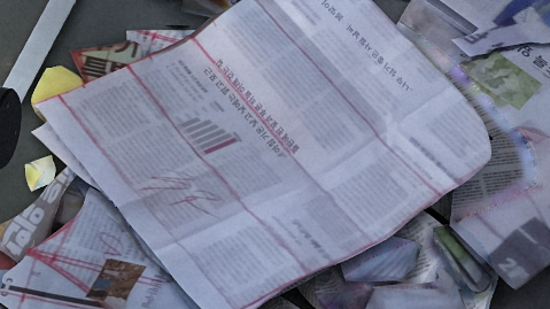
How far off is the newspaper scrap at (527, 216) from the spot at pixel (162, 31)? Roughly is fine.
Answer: Best guess: 41 cm.
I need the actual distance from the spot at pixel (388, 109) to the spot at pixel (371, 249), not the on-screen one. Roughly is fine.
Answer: About 15 cm apart.
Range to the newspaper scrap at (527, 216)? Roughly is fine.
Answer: About 150 cm.
